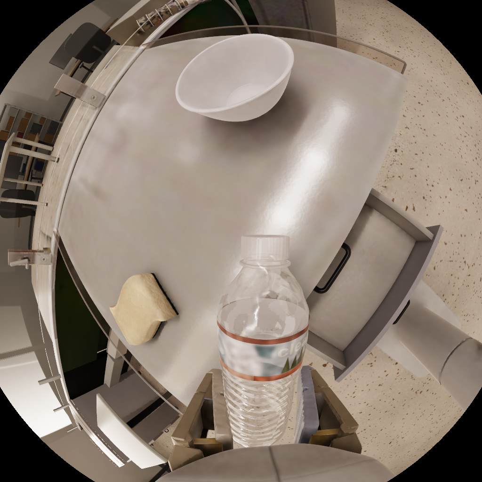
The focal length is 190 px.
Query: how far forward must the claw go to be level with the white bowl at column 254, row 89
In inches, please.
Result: Approximately 1.1 in.
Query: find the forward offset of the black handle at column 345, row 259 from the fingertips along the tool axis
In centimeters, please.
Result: Roughly 13.6 cm.
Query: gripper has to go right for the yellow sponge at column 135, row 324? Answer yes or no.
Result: no
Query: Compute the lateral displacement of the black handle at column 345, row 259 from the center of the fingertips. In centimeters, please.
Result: Maybe 15.1 cm right.
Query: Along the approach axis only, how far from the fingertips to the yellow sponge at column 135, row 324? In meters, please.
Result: Roughly 0.086 m ahead of the tips.
